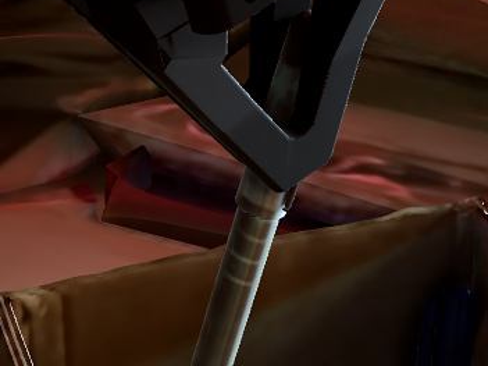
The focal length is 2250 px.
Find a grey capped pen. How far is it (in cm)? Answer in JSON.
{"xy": [216, 334], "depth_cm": 48.5}
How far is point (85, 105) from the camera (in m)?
0.91
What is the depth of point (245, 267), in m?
0.48
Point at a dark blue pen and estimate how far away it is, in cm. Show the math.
Position in the image: (449, 344)
Edge pixels: (420, 324), (474, 329)
Size in the image = sqrt((474 - 420)^2 + (329 - 324)^2) = 54 px
Physical size ≈ 1.3 cm
Distance = focal length * physical size / size in the image = 2250 * 1.3 / 54 = 54.2 cm
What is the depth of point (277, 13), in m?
0.46
